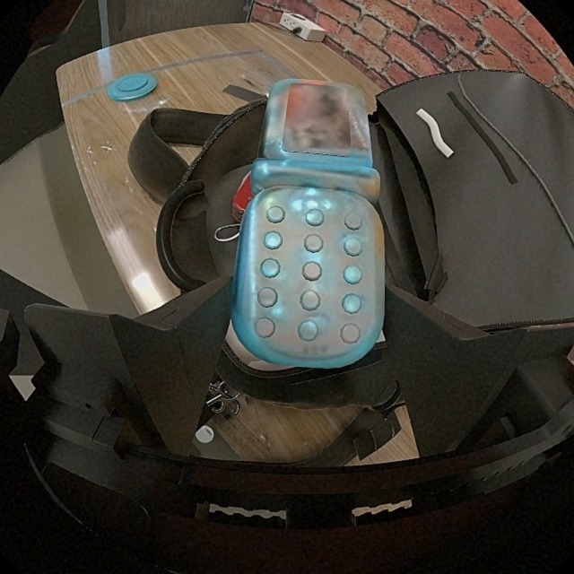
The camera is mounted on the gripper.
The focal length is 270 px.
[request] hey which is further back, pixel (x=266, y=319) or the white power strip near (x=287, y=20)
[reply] the white power strip near (x=287, y=20)
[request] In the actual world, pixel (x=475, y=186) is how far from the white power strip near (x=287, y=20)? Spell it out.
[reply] eighty-two centimetres
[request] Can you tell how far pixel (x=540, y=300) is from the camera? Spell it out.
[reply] fourteen centimetres
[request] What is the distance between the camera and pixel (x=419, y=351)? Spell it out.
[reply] eight centimetres
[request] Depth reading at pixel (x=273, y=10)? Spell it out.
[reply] fifty-nine centimetres
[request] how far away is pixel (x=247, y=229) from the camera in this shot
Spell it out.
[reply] eleven centimetres
